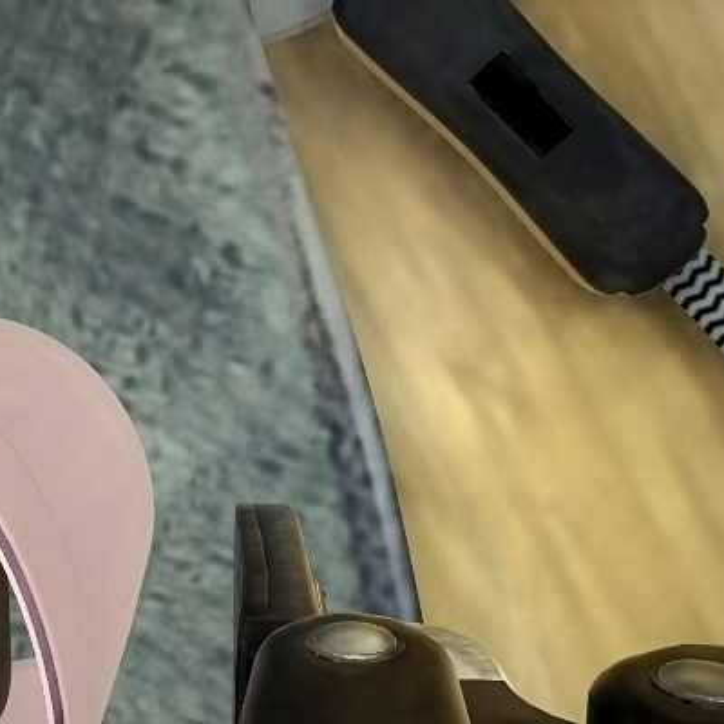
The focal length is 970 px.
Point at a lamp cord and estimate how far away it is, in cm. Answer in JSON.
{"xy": [552, 123], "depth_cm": 12.7}
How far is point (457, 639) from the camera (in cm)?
7.2
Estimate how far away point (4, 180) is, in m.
0.14
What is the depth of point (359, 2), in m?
0.13
